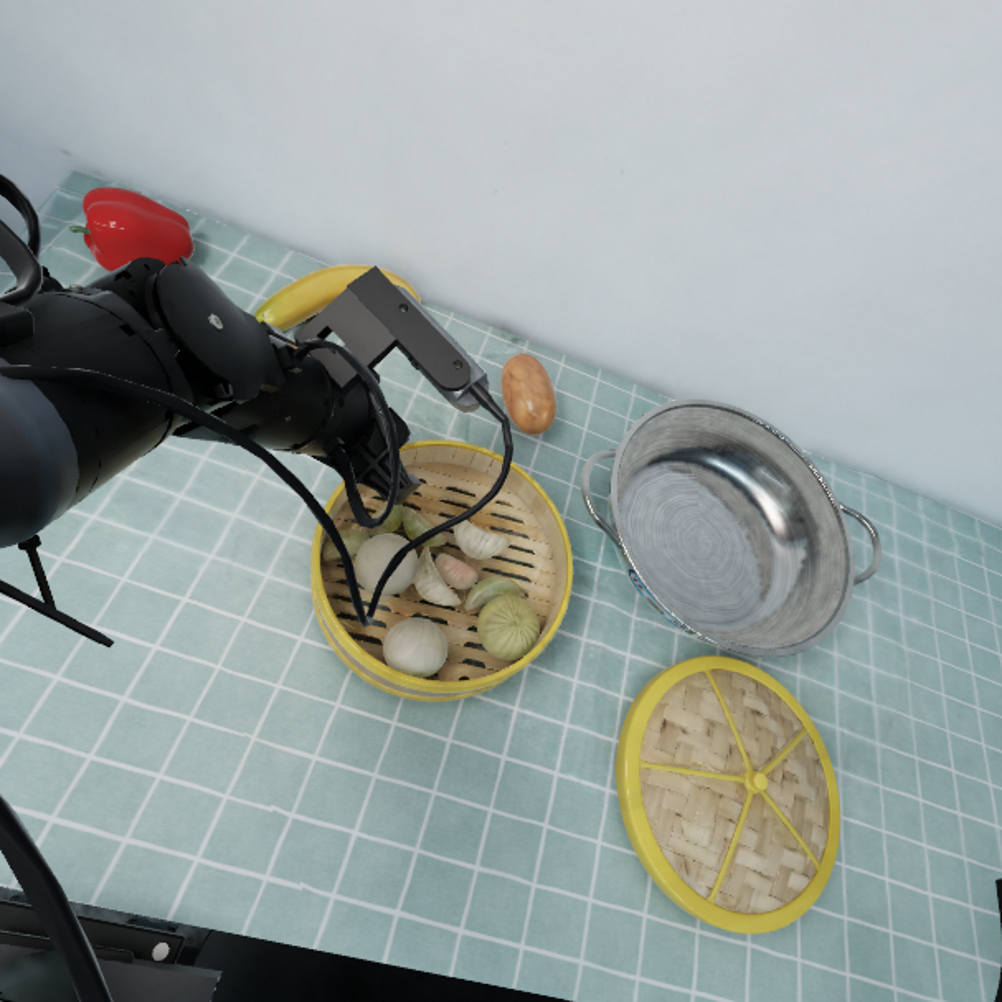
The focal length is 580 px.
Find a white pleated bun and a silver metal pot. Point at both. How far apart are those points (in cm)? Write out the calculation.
White pleated bun: pixel (408, 641), depth ≈ 42.9 cm
Silver metal pot: pixel (745, 548), depth ≈ 65.3 cm
Gap across the image ≈ 33.8 cm
Depth gap = 65.3 - 42.9 = 22.4 cm
Straight-line distance = √(gap across the image² + depth gap²) = √(33.8² + 22.4²) = 40.5 cm
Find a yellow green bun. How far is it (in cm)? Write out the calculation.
Pixel: (510, 633)
Opposite edges: (508, 595), (508, 660)
Size in pixels = 660 - 595 = 65 px
True size ≈ 5.2 cm
Distance = focal length × true size / size in pixels = 580 × 5.2 / 65 = 46.4 cm
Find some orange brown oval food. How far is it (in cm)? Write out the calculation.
Pixel: (517, 373)
Opposite edges: (515, 355), (541, 433)
Size in pixels = √((541 - 515)² + (433 - 355)²) = 82 px
True size ≈ 9.0 cm
Distance = focal length × true size / size in pixels = 580 × 9.0 / 82 = 63.7 cm
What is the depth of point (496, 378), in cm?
65.5
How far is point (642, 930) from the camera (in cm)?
45.8
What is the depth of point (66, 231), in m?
0.573
